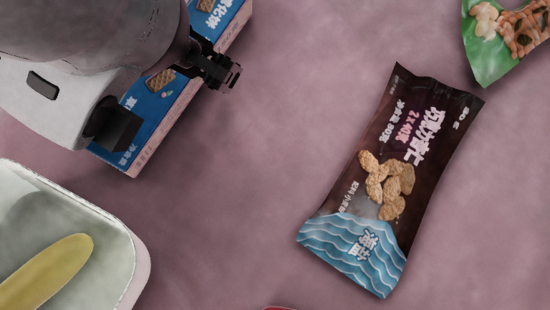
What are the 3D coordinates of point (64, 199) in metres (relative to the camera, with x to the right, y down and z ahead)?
(-0.194, 0.041, 0.512)

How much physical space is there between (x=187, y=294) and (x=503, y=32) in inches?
15.61

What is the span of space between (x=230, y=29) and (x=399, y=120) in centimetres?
18.3

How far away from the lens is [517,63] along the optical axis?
552 millimetres

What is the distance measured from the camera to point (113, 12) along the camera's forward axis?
0.256m

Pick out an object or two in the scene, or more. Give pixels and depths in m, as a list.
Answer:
- yellow banana (36,273): 0.469 m

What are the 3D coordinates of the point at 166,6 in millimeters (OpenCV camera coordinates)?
(-62, -85, 316)

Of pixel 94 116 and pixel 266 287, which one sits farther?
pixel 266 287

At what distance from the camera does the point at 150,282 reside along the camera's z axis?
50.9 centimetres

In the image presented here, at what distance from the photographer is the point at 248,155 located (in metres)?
0.542

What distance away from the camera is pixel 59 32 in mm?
232

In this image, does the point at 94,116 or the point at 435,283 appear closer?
the point at 94,116

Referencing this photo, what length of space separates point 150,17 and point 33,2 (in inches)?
3.80

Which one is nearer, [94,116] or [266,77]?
[94,116]

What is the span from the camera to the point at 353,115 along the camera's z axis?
1.825 ft

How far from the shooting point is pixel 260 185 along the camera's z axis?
0.535m

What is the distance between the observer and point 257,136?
0.546 metres

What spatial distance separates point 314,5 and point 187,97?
6.63 inches
